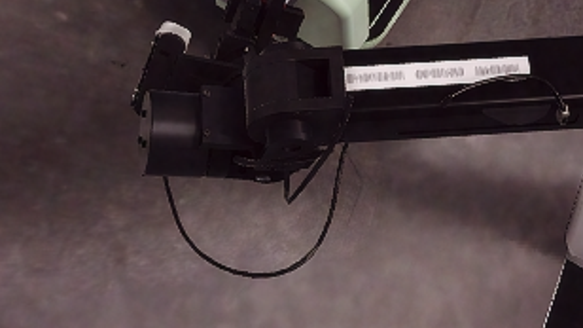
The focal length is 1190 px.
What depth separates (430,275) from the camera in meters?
1.18

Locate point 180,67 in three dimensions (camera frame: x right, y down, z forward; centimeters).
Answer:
(-8.2, -7.1, 87.7)

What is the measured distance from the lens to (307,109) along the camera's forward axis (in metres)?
0.77

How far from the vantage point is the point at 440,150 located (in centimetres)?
122.6

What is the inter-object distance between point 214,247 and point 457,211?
247 millimetres

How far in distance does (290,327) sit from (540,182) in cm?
29.8

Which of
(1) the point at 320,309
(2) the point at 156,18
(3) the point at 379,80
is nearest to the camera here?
(3) the point at 379,80

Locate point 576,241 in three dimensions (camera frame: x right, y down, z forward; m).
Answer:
(0.286, 0.078, 1.194)

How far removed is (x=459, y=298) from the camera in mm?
1170

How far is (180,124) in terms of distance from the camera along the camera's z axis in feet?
2.69

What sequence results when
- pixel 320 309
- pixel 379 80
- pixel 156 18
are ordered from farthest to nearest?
pixel 156 18
pixel 320 309
pixel 379 80

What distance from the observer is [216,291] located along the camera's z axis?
1164mm

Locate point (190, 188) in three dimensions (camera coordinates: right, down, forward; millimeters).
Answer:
(-102, 25, 1201)

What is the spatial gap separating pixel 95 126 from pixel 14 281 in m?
0.18

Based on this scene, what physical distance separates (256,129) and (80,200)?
0.45 meters

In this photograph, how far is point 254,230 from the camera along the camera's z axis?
3.895 feet

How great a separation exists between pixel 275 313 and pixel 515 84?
458 millimetres

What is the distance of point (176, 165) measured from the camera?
0.83m

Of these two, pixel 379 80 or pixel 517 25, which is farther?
pixel 517 25

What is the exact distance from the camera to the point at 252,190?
3.945ft

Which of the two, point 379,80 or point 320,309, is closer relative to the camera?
point 379,80

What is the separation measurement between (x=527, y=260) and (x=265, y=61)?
503 millimetres
